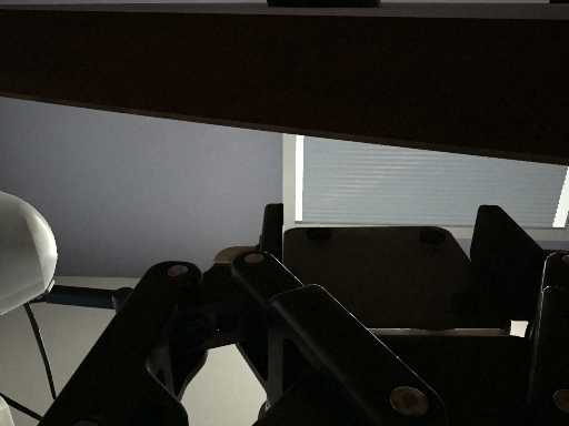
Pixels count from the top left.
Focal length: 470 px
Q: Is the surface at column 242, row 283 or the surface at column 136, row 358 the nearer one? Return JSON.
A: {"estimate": "surface at column 136, row 358"}
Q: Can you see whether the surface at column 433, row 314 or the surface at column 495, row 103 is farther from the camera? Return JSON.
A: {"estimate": "surface at column 433, row 314"}
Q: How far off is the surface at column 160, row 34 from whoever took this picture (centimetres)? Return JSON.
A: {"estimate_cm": 7.7}
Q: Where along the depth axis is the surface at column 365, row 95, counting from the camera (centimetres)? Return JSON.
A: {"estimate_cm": 6.3}
